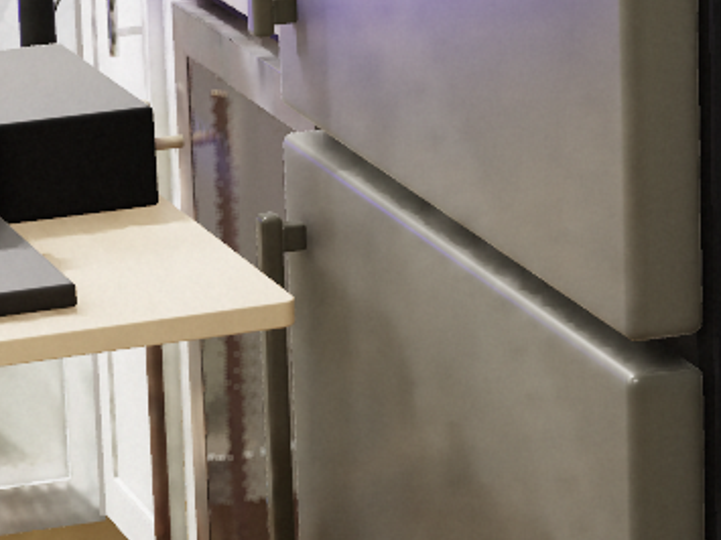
Out of the surface at (x=573, y=524) and the surface at (x=23, y=425), which is closer in?
Answer: the surface at (x=573, y=524)
How do the surface at (x=539, y=502) and the surface at (x=175, y=398) compare, which is closer to the camera?
Answer: the surface at (x=539, y=502)
Please give distance of the surface at (x=573, y=524) from the surface at (x=151, y=419).
Answer: 4.3 feet
What's the distance from my viewpoint to the surface at (x=372, y=153)?
Answer: 11.7 feet
Out of the surface at (x=413, y=45) and the surface at (x=151, y=419), which is closer in?
Answer: the surface at (x=413, y=45)
